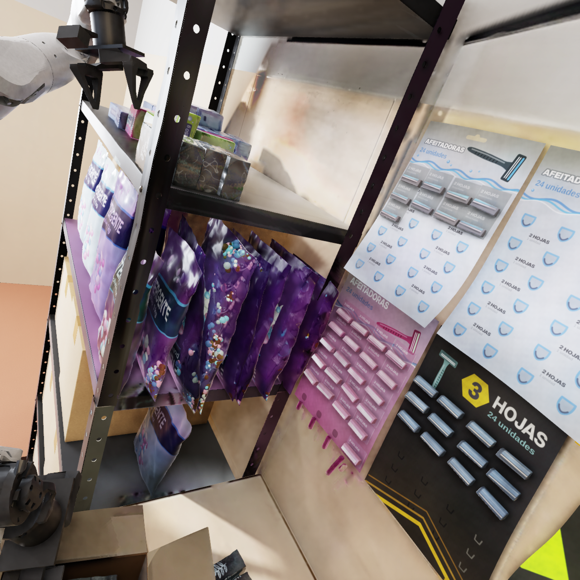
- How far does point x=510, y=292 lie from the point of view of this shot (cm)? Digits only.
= 53.2
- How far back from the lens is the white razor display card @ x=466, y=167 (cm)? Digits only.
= 60.4
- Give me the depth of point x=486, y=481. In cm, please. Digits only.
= 54.7
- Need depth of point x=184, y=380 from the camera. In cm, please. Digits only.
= 69.7
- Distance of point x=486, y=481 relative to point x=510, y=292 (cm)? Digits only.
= 26.7
